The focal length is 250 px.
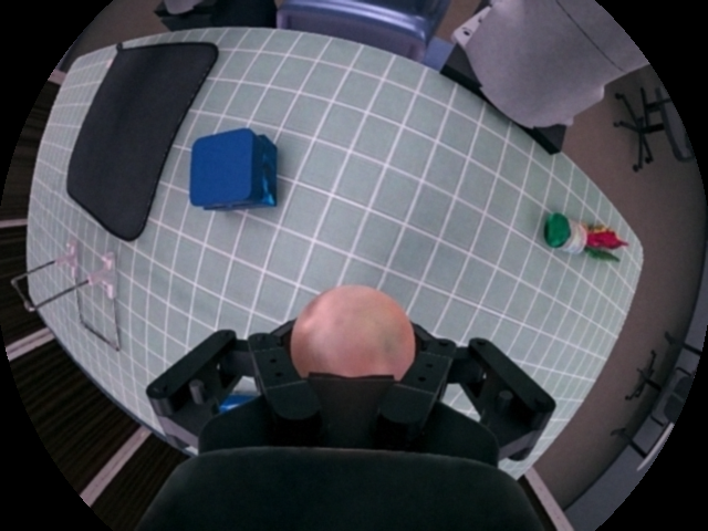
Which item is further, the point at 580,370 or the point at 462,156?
the point at 580,370

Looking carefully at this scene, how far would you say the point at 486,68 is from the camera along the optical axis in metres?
0.17

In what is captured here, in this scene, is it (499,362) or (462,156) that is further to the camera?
(462,156)

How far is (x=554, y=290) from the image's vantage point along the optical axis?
24.7 centimetres

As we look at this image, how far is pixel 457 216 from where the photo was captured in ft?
0.77

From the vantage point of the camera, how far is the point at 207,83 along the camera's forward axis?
0.674 ft

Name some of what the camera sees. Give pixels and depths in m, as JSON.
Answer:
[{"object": "blue block", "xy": [242, 180], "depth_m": 0.168}, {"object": "pale pink connector", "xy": [106, 279], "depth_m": 0.224}, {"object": "colourful toy", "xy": [570, 239], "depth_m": 0.203}]

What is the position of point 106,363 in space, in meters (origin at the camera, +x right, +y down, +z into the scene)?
(-0.463, 0.184, 0.269)

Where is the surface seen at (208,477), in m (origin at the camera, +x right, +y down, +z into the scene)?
(-0.018, 0.026, 0.018)

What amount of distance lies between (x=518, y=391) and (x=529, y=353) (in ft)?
0.91

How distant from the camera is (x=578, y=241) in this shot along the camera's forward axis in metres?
0.20

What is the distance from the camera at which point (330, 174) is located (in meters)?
0.23

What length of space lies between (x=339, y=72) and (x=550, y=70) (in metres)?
0.21

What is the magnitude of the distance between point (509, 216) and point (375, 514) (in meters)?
0.29

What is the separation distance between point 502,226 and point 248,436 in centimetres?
28.0

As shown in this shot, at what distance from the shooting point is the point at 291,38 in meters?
0.20

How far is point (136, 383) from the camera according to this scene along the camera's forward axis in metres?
0.27

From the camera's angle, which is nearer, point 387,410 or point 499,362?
point 387,410
